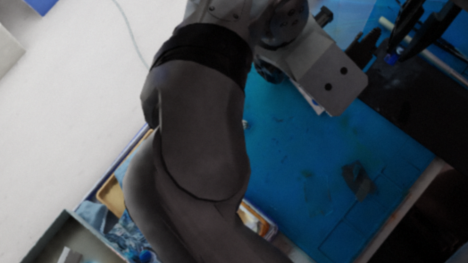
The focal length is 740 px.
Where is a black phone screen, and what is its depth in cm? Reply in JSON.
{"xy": [442, 110], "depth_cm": 71.6}
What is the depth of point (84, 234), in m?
0.691
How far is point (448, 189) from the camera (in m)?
0.958
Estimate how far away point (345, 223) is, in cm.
70.0
